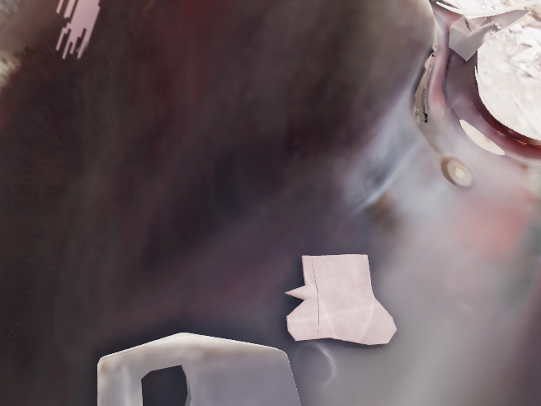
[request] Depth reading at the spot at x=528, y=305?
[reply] Roughly 0.26 m from the viewpoint.
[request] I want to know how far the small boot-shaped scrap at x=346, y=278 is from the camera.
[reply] I'd say 0.24 m.
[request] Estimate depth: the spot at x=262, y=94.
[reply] The depth is 0.17 m.
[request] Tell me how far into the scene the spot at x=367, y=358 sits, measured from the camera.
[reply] Roughly 0.24 m.
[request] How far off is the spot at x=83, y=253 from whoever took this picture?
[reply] The depth is 0.15 m.
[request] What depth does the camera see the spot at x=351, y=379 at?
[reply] Around 0.23 m.
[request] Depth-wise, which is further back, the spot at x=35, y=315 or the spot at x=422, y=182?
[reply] It would be the spot at x=422, y=182.
